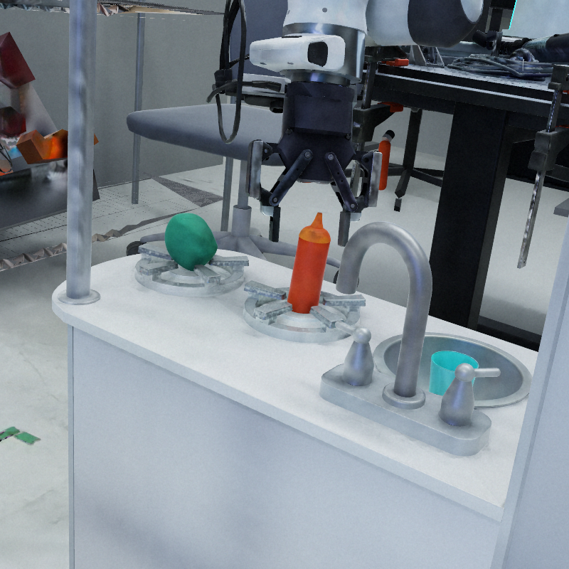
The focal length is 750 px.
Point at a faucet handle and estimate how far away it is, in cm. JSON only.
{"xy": [363, 363], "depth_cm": 67.3}
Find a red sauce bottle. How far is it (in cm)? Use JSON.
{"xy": [311, 281], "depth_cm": 81.5}
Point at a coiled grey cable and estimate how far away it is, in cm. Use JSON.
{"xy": [503, 63], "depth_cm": 107.6}
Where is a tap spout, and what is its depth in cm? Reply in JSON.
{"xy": [417, 314], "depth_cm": 63.0}
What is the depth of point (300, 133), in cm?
78.6
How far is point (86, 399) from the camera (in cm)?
81.8
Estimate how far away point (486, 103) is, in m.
0.96
